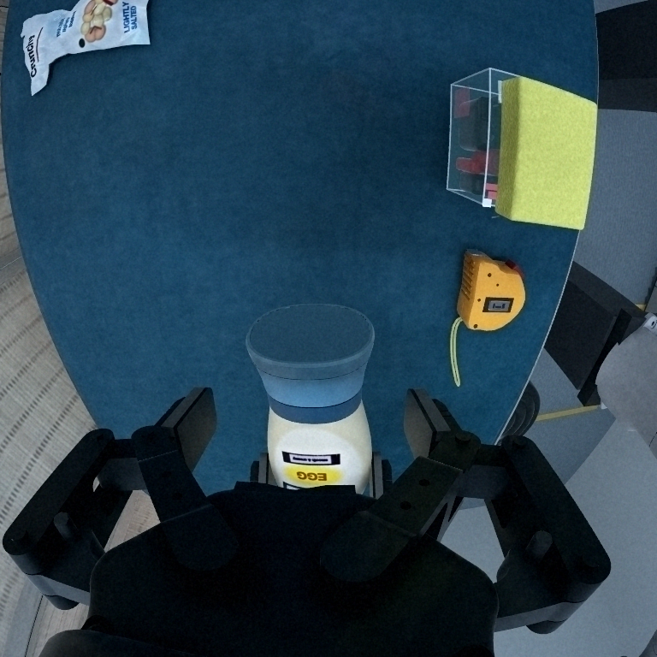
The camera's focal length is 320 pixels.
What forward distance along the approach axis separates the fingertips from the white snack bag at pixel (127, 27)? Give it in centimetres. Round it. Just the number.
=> 9
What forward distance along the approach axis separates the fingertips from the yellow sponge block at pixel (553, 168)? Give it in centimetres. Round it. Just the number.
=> 5
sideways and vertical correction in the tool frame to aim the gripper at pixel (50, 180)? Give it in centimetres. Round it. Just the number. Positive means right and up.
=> -31, 17
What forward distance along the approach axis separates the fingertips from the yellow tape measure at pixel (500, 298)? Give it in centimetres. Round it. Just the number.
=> 15
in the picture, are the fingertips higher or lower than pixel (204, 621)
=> higher
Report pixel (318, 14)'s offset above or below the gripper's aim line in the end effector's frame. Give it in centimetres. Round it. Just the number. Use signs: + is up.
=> 28
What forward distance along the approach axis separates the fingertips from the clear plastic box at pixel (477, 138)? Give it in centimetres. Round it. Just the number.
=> 9
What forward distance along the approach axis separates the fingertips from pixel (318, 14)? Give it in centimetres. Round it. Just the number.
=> 11
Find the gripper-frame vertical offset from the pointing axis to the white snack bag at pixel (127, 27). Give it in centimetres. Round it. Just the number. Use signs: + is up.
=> 30
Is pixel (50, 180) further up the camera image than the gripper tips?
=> yes
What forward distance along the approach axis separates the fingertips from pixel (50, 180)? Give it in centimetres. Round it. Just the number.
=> 15
